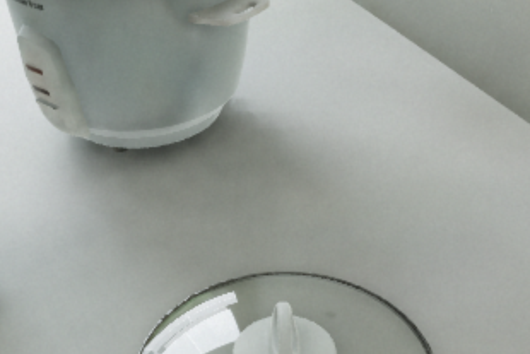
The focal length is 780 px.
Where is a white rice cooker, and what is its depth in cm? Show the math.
Pixel: (115, 47)
Edges: (20, 56), (245, 49)
Apparent size = √((245 - 20)² + (56 - 49)²) = 225 px
Real size ≈ 19.1 cm
Distance = focal length × real size / apparent size = 780 × 19.1 / 225 = 66.2 cm
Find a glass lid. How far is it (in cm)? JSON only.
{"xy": [339, 346], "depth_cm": 48.9}
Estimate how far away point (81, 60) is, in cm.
62.4
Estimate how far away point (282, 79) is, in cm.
82.8
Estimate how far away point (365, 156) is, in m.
0.700
